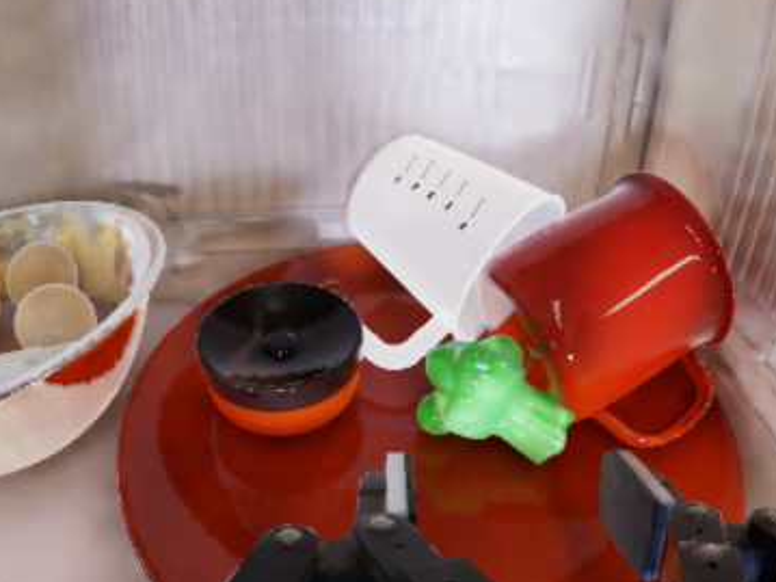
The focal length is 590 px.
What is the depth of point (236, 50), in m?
0.264
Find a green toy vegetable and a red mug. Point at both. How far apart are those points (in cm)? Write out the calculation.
Green toy vegetable: pixel (487, 371), depth ≈ 20.9 cm
Red mug: pixel (645, 314), depth ≈ 20.6 cm
Gap in the image plane ≈ 6.2 cm
Depth gap = 20.9 − 20.6 = 0.3 cm
Total distance = √(gap in the image plane² + depth gap²) = √(6.2² + 0.3²) = 6.2 cm
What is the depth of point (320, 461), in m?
0.226
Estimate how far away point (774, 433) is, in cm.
21.3
